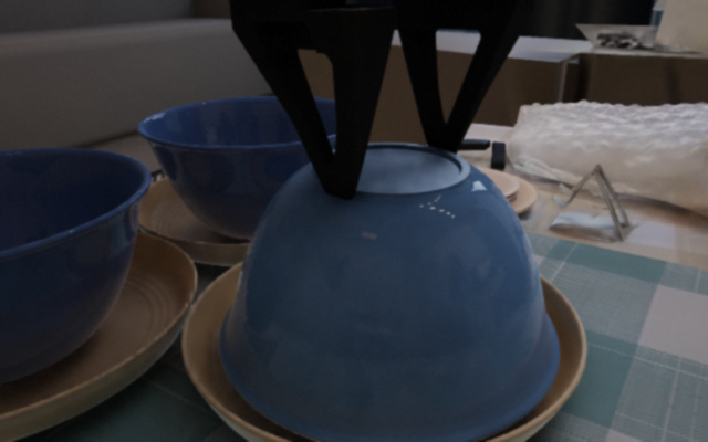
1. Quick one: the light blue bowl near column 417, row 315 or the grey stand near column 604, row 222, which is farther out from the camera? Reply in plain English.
That's the grey stand.
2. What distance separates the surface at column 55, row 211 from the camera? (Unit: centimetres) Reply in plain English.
It's 34.8 cm away.
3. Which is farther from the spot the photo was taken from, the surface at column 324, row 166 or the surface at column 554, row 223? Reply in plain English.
Looks like the surface at column 554, row 223.
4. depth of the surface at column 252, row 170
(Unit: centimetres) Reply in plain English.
I'd estimate 35.8 cm.
